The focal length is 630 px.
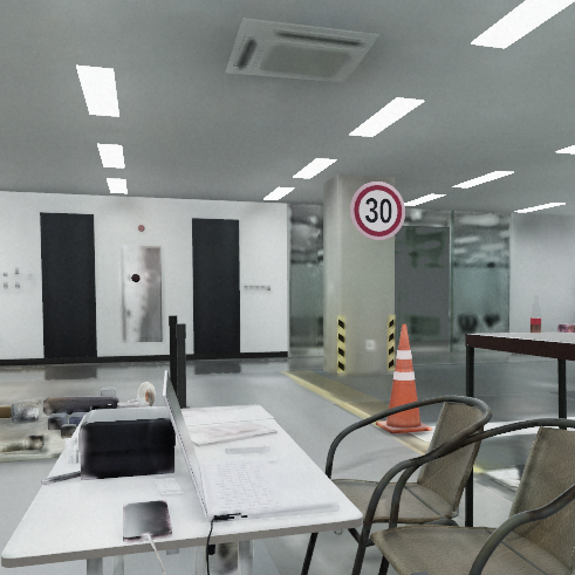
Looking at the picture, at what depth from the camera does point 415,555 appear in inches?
60.81

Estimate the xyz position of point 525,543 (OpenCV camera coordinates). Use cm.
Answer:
(65.1, 72.0, 162.6)

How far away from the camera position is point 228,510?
1.117 meters

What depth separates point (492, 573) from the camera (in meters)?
1.432

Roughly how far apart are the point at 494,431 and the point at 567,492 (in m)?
0.495

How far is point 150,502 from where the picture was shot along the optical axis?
3.879 ft

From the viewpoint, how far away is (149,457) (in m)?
1.402

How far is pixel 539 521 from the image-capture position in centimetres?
162.6

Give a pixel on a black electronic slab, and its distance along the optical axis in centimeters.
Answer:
(135, 513), 112.6 centimeters

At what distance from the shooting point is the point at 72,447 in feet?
5.032

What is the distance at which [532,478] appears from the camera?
1.710 metres

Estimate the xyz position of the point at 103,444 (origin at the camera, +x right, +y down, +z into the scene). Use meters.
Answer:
(-0.393, 0.359, 1.379)

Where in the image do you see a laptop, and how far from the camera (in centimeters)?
(219, 483), 128.3 centimeters

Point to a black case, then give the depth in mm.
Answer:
[137, 446], 1393 mm
